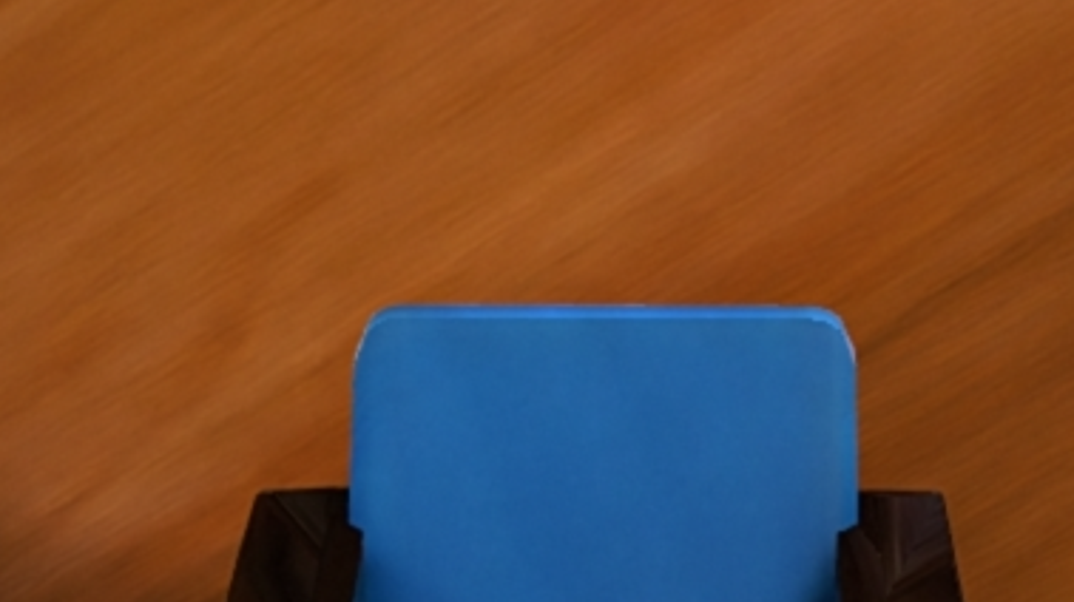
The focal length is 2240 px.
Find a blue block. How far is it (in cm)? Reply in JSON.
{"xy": [646, 589], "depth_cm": 12.5}
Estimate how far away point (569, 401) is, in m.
0.13
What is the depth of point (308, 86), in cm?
19.5
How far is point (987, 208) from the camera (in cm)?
20.3
